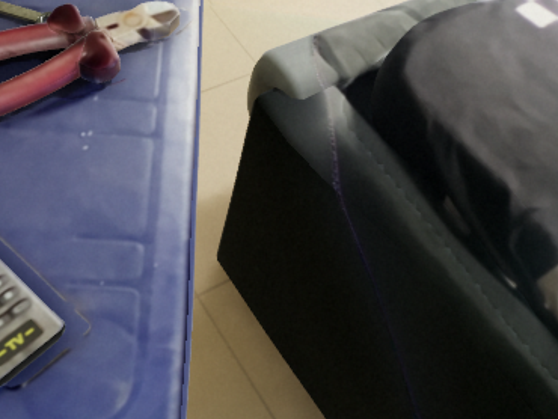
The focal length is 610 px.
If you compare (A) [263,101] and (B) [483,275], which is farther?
(A) [263,101]

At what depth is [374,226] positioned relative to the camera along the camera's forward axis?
64.6cm

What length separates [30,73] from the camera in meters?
0.360

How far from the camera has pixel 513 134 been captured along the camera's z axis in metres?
0.643

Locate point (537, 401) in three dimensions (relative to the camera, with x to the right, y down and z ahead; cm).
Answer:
(23.7, 17.7, 57.7)

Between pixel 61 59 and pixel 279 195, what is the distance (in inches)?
16.58

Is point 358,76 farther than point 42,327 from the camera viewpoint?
Yes

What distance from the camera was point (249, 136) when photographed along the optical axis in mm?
763

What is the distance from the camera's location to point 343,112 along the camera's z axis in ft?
2.388

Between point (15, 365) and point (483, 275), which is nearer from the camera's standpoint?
point (15, 365)

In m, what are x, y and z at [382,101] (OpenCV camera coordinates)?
(0.116, -0.122, 0.706)

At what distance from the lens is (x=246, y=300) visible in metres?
1.030

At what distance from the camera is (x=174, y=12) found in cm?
41.7

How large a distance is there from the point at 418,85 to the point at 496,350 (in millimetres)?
288

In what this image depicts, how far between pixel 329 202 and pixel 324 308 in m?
0.186

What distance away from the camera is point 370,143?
27.84 inches

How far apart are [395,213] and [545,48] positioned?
0.283m

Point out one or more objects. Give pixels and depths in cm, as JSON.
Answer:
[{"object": "red handled pliers", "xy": [71, 32], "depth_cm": 38.2}]
